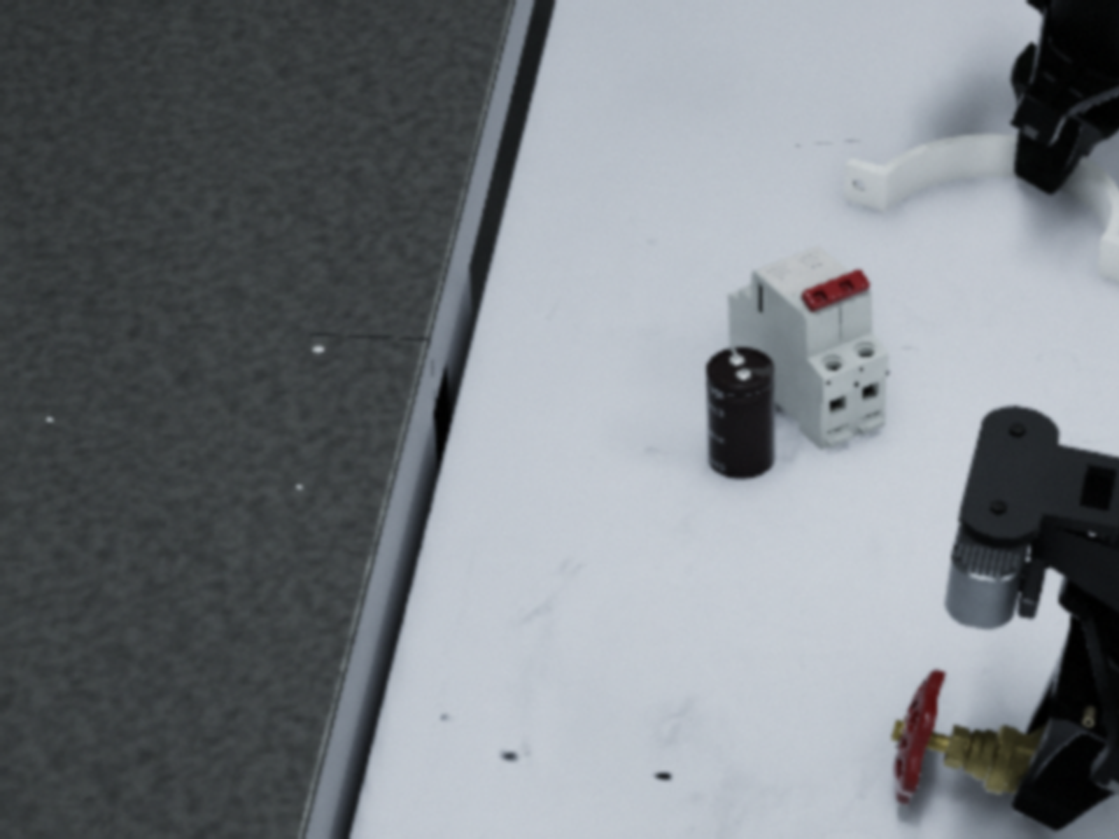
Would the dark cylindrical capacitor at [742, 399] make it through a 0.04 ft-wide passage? No
